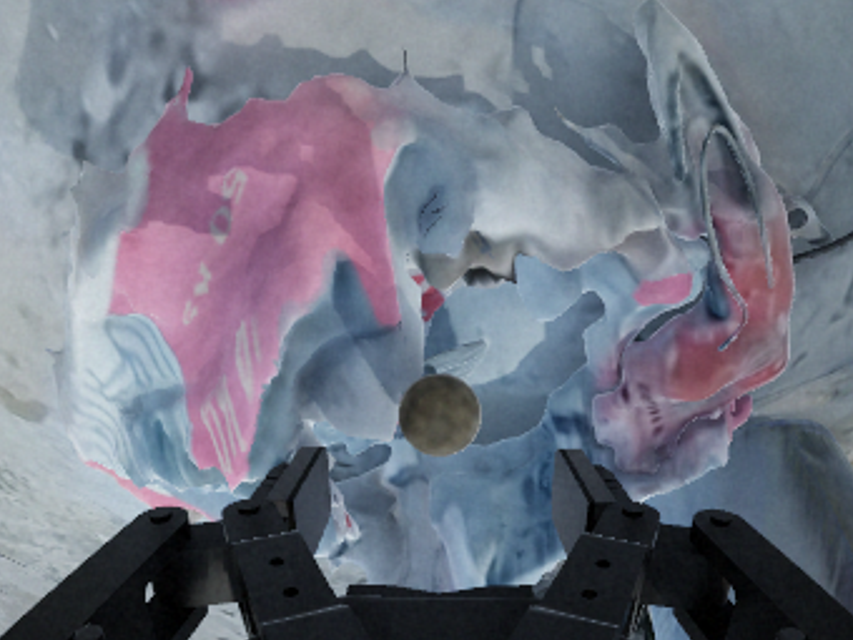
### Given the gripper's current pointing direction, how far ahead of the fingertips is the trowel (m)? Digits only.
0.038

### left or right to line up w/ point x=784, y=302?
right

### How far away is point x=513, y=448 from the hand's fingertips (m)? Digits only.
0.332

### What depth would a depth sensor at the camera report for point x=784, y=302 (m)? Digits only.
0.332

